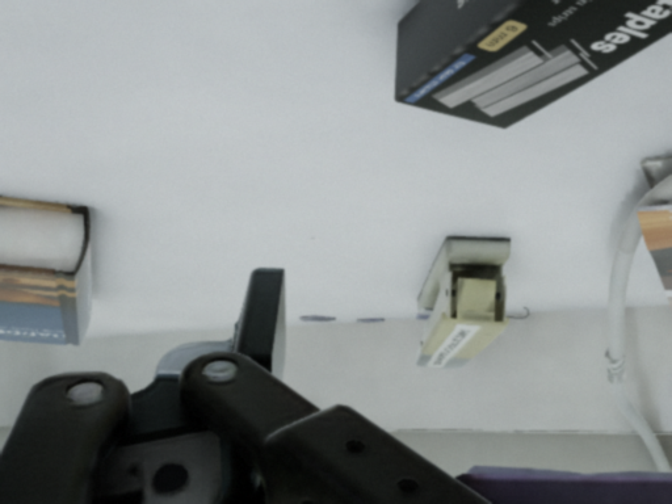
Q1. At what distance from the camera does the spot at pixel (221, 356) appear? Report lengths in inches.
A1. 4.5 in

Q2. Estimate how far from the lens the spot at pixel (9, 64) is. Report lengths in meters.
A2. 0.271 m

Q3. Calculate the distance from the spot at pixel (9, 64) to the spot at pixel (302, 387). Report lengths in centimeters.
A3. 51.5 cm

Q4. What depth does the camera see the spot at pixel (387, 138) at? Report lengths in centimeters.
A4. 32.1 cm

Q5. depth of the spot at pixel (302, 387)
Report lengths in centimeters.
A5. 73.8 cm

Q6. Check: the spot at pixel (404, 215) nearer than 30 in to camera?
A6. Yes

